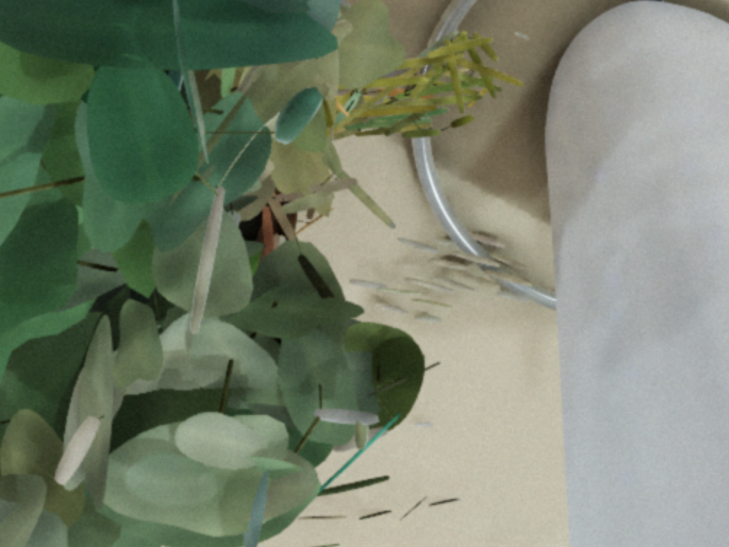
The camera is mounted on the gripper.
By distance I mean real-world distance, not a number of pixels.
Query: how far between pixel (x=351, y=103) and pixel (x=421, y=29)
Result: I'd say 8.6 cm.
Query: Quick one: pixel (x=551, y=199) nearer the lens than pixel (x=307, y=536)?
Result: yes
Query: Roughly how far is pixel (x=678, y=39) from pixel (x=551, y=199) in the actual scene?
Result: Estimated: 5.1 cm.
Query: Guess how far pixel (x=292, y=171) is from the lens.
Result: Roughly 38.0 cm.
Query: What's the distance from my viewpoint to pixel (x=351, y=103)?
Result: The camera is 40.7 cm from pixel (x=351, y=103).
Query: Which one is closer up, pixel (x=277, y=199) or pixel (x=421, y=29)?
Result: The nearer one is pixel (x=277, y=199).
